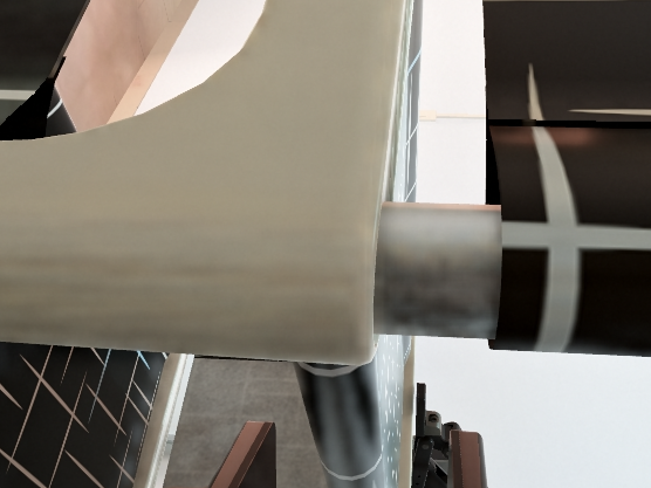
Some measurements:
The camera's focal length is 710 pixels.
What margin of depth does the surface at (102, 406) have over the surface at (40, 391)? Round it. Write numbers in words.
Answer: seven centimetres
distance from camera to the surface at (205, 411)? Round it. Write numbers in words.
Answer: fifty-four centimetres
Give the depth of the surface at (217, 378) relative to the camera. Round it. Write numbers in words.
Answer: fifty-five centimetres
